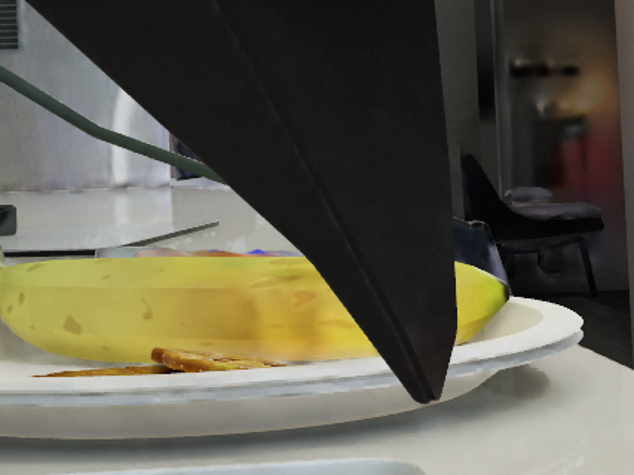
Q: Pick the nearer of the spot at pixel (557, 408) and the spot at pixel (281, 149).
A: spot at pixel (281, 149)
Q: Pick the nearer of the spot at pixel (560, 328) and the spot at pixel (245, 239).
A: spot at pixel (560, 328)
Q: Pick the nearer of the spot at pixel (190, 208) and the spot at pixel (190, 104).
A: spot at pixel (190, 104)
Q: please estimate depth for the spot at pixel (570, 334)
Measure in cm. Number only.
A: 48.7
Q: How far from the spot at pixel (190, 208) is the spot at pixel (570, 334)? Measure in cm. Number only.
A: 133.7
